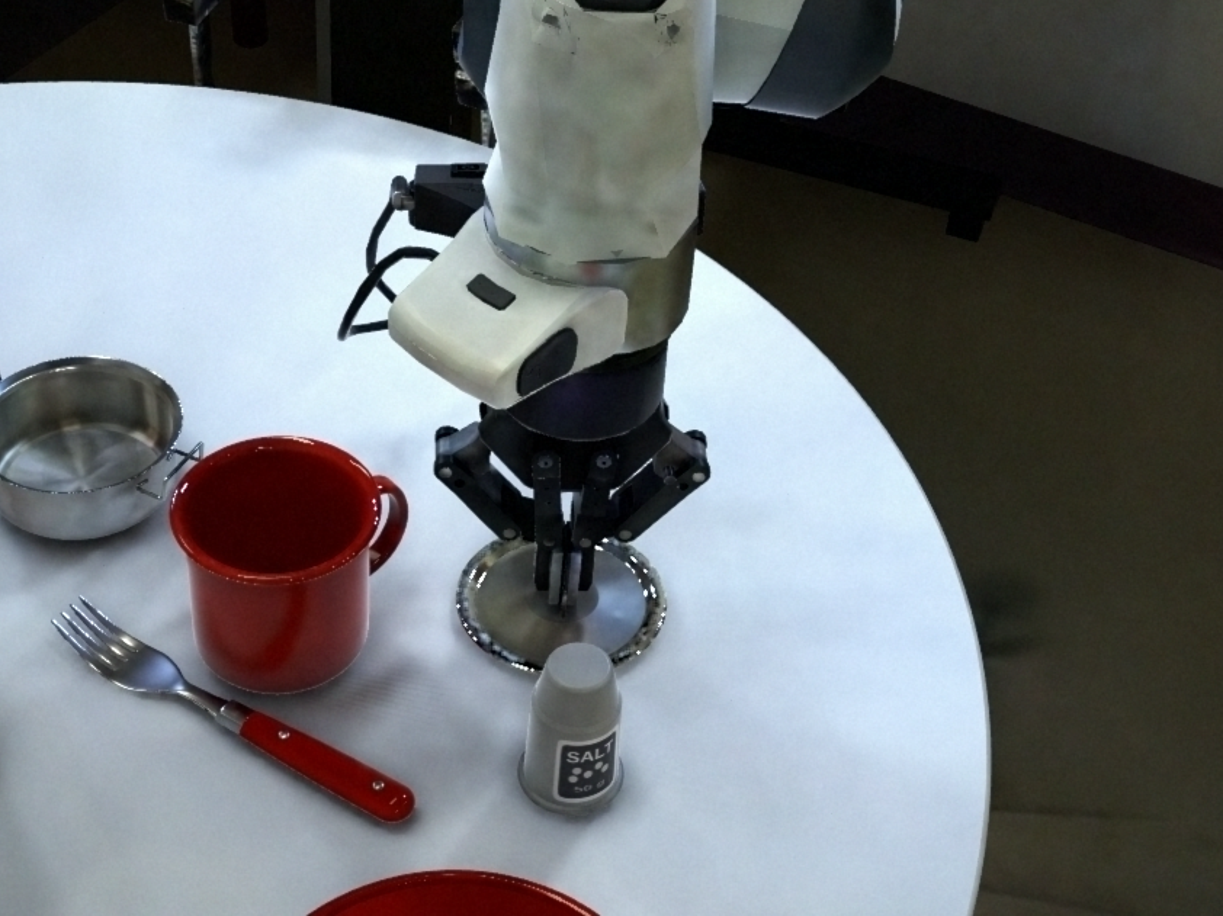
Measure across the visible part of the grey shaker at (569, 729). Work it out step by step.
Physical size ≈ 4.0 cm
Endpoints: (527, 729), (619, 729)
Apparent size = 619 - 527 = 92 px
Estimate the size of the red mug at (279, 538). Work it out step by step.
Physical size ≈ 11.4 cm
Endpoints: (227, 682), (315, 440)
Apparent size = √((315 - 227)² + (682 - 440)²) = 258 px
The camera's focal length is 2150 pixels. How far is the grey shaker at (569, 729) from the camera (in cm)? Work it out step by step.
Depth = focal length · physical size / apparent size = 2150 · 4.0 / 92 = 93.5 cm
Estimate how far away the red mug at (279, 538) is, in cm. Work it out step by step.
Depth = focal length · physical size / apparent size = 2150 · 11.4 / 258 = 95.0 cm
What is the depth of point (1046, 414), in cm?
231.5
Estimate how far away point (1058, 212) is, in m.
2.611
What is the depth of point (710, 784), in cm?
94.7
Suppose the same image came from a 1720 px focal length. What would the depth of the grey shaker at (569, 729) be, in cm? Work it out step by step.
Depth = focal length · physical size / apparent size = 1720 · 4.0 / 92 = 74.8 cm
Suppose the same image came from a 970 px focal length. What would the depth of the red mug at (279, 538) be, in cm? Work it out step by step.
Depth = focal length · physical size / apparent size = 970 · 11.4 / 258 = 42.9 cm
